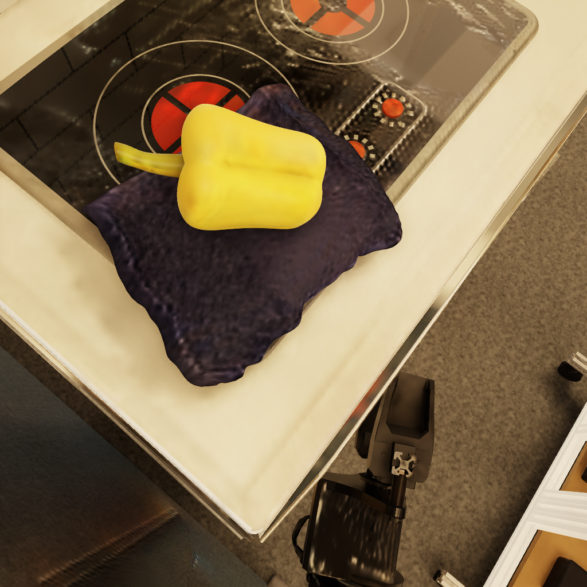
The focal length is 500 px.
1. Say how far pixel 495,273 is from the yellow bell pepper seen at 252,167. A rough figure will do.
The estimated distance from the yellow bell pepper seen at 252,167 to pixel 495,273 is 93 centimeters.
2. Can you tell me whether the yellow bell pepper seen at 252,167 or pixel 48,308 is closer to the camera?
Between the yellow bell pepper seen at 252,167 and pixel 48,308, the one that comes first in depth is the yellow bell pepper seen at 252,167.
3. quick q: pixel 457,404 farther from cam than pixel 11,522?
yep
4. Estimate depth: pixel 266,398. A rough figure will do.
The depth at pixel 266,398 is 22 centimeters.
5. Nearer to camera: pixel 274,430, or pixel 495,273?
Of pixel 495,273 and pixel 274,430, the one nearer the lens is pixel 274,430.
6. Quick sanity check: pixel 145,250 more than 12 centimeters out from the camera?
yep
